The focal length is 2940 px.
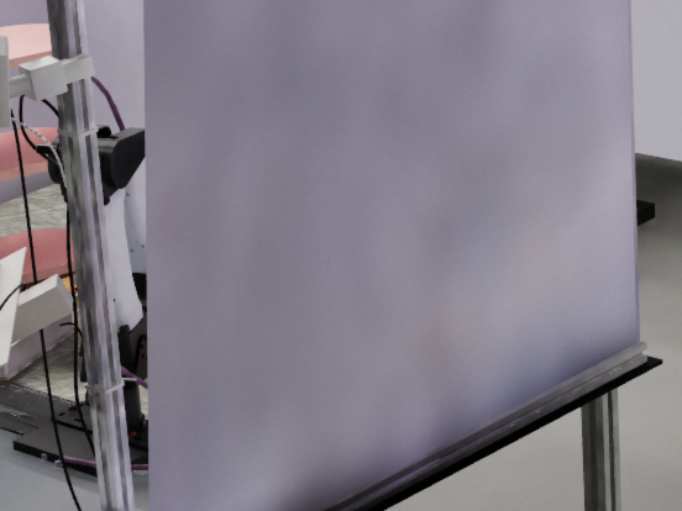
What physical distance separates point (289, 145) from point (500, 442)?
25.96 inches

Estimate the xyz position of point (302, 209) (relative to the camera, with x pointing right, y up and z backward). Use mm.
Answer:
(-47, 56, -3586)

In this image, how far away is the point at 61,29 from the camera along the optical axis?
3.300 metres

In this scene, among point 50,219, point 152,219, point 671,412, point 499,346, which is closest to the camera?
point 152,219

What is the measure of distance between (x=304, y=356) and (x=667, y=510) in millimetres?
1833

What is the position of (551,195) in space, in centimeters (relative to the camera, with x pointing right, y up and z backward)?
(28.8, 8.2, -401.7)

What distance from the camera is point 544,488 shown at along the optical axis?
5.458m

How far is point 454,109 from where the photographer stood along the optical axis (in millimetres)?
3813

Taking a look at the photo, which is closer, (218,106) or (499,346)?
(218,106)

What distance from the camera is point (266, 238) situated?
3.537 m

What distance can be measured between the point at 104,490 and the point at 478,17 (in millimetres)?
807

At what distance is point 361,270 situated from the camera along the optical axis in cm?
371.5

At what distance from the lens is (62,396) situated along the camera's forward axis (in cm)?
403.7

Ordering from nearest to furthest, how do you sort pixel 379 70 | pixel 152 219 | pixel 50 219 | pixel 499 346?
pixel 152 219, pixel 379 70, pixel 499 346, pixel 50 219

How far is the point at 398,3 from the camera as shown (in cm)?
366.4

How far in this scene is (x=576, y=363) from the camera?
4.131 meters

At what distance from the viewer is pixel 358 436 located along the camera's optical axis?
12.371 feet

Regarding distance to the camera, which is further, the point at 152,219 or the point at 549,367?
the point at 549,367

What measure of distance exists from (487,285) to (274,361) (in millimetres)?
443

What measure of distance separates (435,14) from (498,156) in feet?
0.858

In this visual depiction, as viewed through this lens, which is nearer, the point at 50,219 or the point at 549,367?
the point at 549,367

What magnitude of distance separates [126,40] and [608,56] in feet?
3.397

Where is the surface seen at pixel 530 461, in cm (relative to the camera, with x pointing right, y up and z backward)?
(36.0, -39.0, -557.8)
